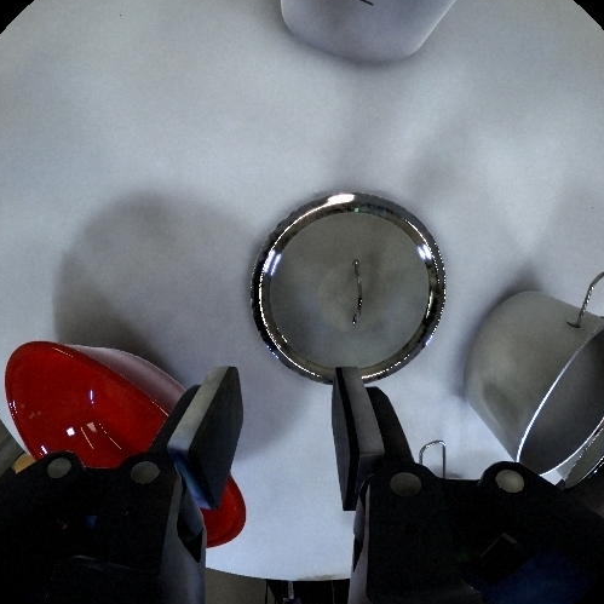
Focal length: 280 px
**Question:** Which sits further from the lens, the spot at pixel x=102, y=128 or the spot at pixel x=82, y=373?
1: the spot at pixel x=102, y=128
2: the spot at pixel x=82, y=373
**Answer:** 2

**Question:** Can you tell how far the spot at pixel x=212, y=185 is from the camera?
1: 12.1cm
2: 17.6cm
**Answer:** 1

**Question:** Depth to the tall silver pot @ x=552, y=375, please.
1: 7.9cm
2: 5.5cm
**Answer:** 1

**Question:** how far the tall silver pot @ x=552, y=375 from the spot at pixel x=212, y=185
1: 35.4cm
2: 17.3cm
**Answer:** 2

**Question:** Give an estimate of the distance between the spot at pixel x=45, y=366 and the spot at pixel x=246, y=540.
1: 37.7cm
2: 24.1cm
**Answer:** 2

